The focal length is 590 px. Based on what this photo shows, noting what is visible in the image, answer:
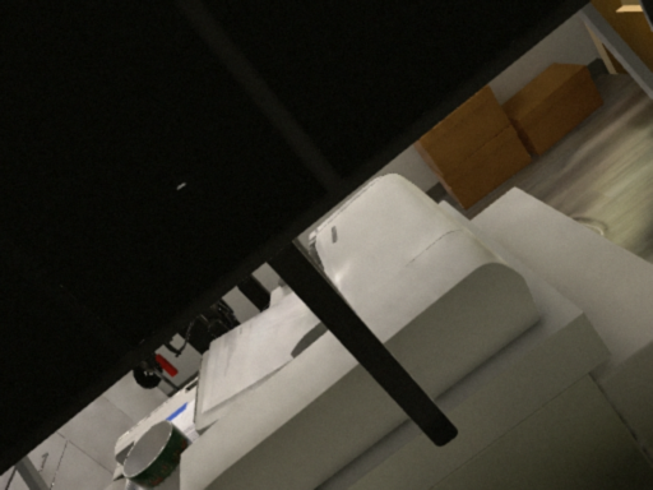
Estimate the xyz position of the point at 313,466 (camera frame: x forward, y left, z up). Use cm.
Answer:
(80.1, 1.8, -30.2)

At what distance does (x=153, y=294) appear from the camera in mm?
511

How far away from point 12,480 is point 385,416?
2012 millimetres

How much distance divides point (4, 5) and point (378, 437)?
0.651 metres

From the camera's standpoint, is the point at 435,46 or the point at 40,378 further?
the point at 40,378

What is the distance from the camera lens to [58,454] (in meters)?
2.500

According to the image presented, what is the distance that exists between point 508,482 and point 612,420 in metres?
0.168

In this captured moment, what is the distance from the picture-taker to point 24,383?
52.0 centimetres

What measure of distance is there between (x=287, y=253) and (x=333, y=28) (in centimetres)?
19.3

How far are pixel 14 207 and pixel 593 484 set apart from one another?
2.724ft

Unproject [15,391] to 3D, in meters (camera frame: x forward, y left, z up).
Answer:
(0.521, 0.276, -0.130)

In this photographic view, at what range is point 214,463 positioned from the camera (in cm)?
80.1

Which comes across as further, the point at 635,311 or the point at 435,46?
the point at 635,311

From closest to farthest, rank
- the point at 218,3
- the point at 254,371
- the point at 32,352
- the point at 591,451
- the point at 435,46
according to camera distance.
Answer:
the point at 218,3 < the point at 435,46 < the point at 32,352 < the point at 591,451 < the point at 254,371

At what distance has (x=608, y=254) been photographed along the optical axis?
0.949 metres

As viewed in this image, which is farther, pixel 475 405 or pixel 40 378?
pixel 475 405

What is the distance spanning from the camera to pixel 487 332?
0.772 m

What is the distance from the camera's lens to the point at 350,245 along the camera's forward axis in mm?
1011

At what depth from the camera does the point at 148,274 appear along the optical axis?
504 millimetres

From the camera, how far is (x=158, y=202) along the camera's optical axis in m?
0.484

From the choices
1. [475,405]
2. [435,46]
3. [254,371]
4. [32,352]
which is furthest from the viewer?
[254,371]

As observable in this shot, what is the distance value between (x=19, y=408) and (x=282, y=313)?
556 mm

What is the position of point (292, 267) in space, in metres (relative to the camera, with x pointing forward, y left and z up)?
(0.531, 0.031, -0.020)
